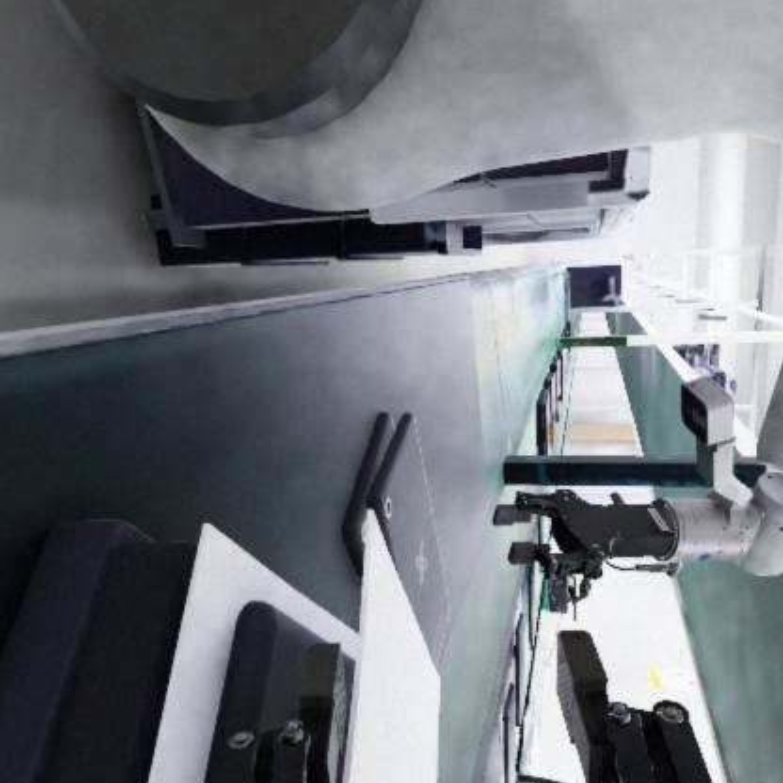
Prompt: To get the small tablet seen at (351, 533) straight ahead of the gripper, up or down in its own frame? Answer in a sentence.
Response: Move down.

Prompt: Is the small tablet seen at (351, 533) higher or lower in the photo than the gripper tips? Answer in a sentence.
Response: The small tablet seen at (351, 533) is higher in the photo.

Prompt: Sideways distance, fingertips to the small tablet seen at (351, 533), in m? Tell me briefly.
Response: Just about 0.045m to the left.

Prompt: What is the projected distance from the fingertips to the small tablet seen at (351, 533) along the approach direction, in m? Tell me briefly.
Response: 0.245m or so.

